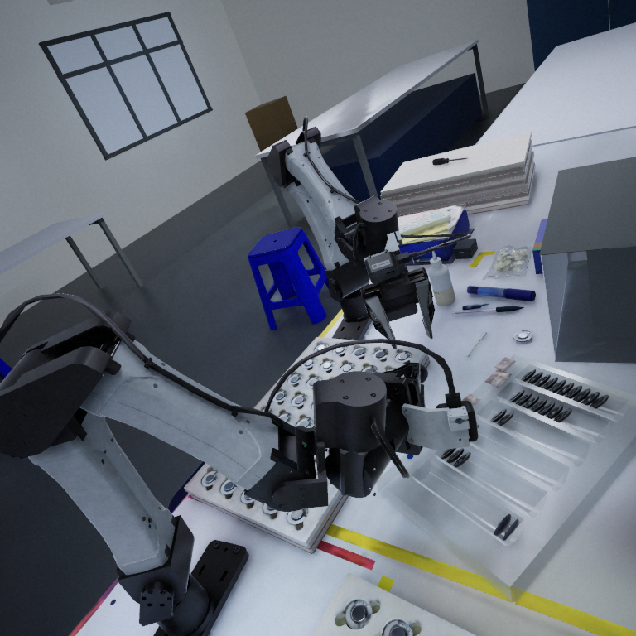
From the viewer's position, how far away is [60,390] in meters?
0.38

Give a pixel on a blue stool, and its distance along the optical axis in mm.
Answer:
[277, 257], 2558 mm

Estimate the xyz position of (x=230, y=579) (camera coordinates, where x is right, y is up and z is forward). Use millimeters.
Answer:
(-117, -349, 631)

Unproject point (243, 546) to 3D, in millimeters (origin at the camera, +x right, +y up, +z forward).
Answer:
(-107, -331, 685)

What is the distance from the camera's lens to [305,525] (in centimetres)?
63.7

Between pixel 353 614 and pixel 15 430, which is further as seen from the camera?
pixel 353 614

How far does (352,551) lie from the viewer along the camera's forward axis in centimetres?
61.7

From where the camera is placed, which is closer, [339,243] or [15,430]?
[15,430]

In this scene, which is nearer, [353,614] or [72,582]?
[353,614]

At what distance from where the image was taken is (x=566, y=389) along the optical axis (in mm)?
684

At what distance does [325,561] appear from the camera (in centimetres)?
62.0

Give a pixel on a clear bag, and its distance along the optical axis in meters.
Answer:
[517, 267], 1.015 meters

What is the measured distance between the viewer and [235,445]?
44.7 centimetres

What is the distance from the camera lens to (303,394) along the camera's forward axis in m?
0.88

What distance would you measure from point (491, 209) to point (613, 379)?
0.75 metres

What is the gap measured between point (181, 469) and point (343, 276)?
4.731 feet

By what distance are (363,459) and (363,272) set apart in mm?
584

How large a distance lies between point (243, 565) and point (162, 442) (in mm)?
1747

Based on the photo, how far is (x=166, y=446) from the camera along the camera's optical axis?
221.7 cm
